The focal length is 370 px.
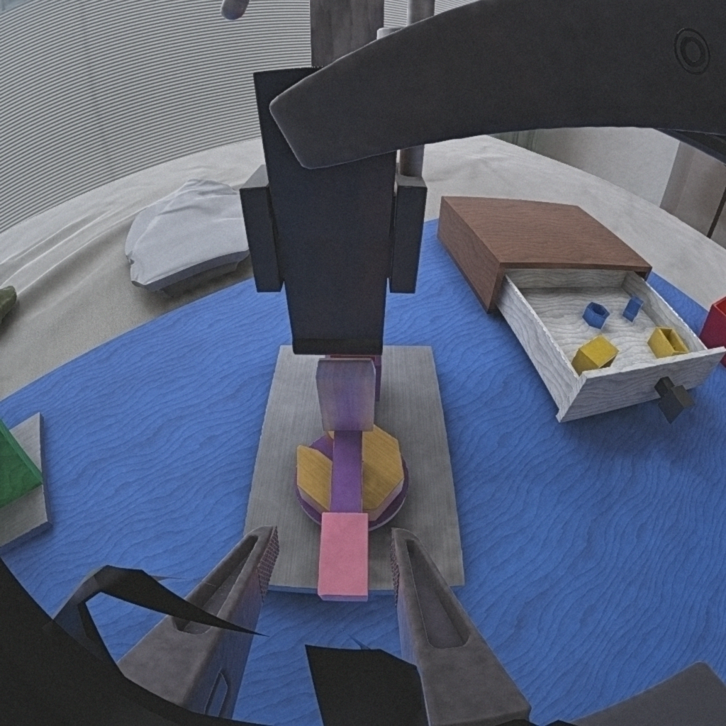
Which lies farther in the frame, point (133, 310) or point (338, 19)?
point (133, 310)

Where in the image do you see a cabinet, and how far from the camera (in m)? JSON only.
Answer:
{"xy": [547, 257], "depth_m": 0.264}

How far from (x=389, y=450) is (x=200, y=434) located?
125 millimetres

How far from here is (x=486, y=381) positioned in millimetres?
240

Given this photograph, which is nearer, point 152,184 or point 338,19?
point 338,19

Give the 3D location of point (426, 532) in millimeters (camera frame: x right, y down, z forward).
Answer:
(29, 77, 152)

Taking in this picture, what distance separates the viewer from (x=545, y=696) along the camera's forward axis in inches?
4.06

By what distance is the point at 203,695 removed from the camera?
0.134 ft

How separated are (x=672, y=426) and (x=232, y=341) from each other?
34.7 cm

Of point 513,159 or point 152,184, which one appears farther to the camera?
point 513,159

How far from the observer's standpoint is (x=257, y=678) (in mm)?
116

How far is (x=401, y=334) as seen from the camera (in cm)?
27.3

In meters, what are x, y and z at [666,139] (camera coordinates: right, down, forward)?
(1.382, -1.018, 1.029)

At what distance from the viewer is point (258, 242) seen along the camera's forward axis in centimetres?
7.3

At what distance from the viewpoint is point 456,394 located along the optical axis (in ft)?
0.76

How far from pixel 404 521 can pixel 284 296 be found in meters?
0.22

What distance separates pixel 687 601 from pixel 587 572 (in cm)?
8.0

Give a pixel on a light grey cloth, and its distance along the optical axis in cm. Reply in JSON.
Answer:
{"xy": [162, 248], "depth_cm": 36.7}

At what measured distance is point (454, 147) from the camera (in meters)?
0.88
